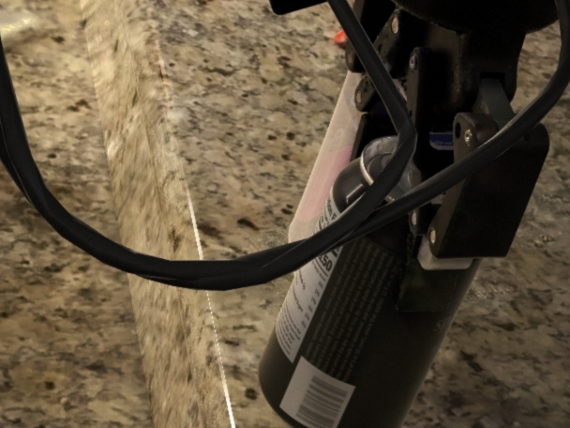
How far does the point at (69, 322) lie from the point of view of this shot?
1059 mm.
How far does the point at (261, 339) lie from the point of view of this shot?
909 mm.
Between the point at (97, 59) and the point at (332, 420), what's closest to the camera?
The point at (332, 420).
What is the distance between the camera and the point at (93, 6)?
1290 mm.
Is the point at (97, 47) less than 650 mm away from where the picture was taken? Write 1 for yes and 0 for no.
0
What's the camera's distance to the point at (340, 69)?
1133 mm.
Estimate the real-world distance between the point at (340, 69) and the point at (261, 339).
272 mm.
